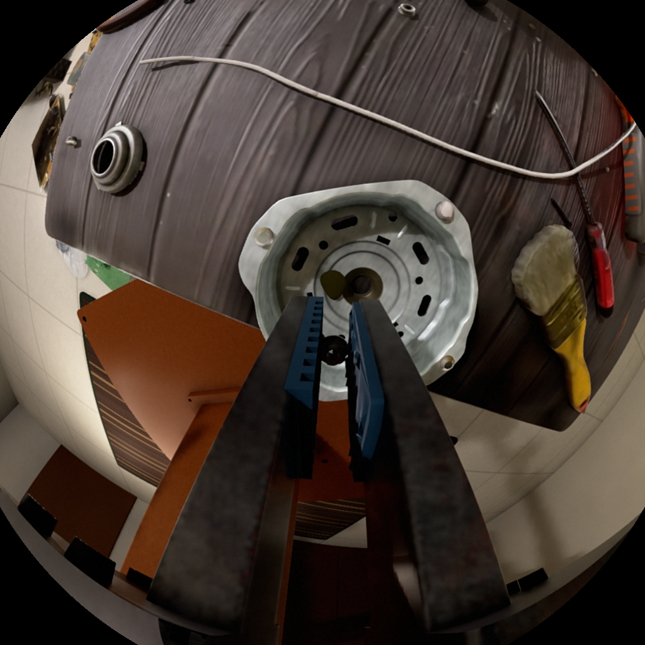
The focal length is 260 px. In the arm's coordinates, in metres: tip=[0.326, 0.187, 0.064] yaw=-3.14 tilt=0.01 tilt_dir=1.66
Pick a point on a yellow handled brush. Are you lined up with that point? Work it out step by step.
Yellow handled brush: pixel (543, 270)
Going straight down, the gripper lands at: (333, 291)
Offset right in the image: about 0.114 m
Offset up in the image: about 0.022 m
Image right, in the arm's axes = (cos(yaw), sin(yaw)) = (cos(-3.14), sin(-3.14)) = (-1.000, -0.002)
Image up, in the arm's axes = (-sin(yaw), cos(yaw)) = (0.002, -1.000)
Move = offset right * image right + offset up * image up = 0.114 * (-1.000, -0.002) + 0.022 * (0.002, -1.000) = (-0.114, -0.022) m
New position = tip + move = (0.326, 0.187) + (-0.114, -0.022) = (0.212, 0.165) m
Length of the move = sqrt((-0.114)^2 + (-0.022)^2) = 0.116 m
Lined up (within 0.02 m)? 0.116 >= 0.02, so no
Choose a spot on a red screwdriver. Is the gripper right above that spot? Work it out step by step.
Red screwdriver: pixel (598, 252)
Going straight down, the gripper lands at: (333, 291)
Offset right in the image: about 0.172 m
Offset up in the image: about 0.044 m
Image right, in the arm's axes = (cos(yaw), sin(yaw)) = (cos(-3.14), sin(-3.14)) = (-1.000, -0.002)
Image up, in the arm's axes = (-sin(yaw), cos(yaw)) = (0.002, -1.000)
Move = offset right * image right + offset up * image up = 0.172 * (-1.000, -0.002) + 0.044 * (0.002, -1.000) = (-0.172, -0.044) m
New position = tip + move = (0.326, 0.187) + (-0.172, -0.044) = (0.154, 0.143) m
Length of the move = sqrt((-0.172)^2 + (-0.044)^2) = 0.178 m
Lined up (within 0.02 m)? 0.178 >= 0.02, so no
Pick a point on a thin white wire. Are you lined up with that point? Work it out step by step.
Thin white wire: pixel (263, 70)
Going straight down, the gripper lands at: (333, 291)
Offset right in the image: about -0.036 m
Offset up in the image: about 0.108 m
Image right, in the arm's axes = (cos(yaw), sin(yaw)) = (cos(-3.14), sin(-3.14)) = (-1.000, -0.002)
Image up, in the arm's axes = (-sin(yaw), cos(yaw)) = (0.002, -1.000)
Move = offset right * image right + offset up * image up = -0.036 * (-1.000, -0.002) + 0.108 * (0.002, -1.000) = (0.036, -0.108) m
New position = tip + move = (0.326, 0.187) + (0.036, -0.108) = (0.362, 0.079) m
Length of the move = sqrt(0.036^2 + (-0.108)^2) = 0.114 m
Lined up (within 0.02 m)? 0.114 >= 0.02, so no
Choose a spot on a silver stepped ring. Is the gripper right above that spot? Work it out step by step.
Silver stepped ring: pixel (119, 176)
Going straight down, the gripper lands at: (333, 291)
Offset right in the image: about -0.117 m
Offset up in the image: about 0.065 m
Image right, in the arm's axes = (cos(yaw), sin(yaw)) = (cos(-3.14), sin(-3.14)) = (-1.000, -0.002)
Image up, in the arm's axes = (-sin(yaw), cos(yaw)) = (0.002, -1.000)
Move = offset right * image right + offset up * image up = -0.117 * (-1.000, -0.002) + 0.065 * (0.002, -1.000) = (0.117, -0.065) m
New position = tip + move = (0.326, 0.187) + (0.117, -0.065) = (0.443, 0.122) m
Length of the move = sqrt(0.117^2 + (-0.065)^2) = 0.134 m
Lined up (within 0.02 m)? 0.134 >= 0.02, so no
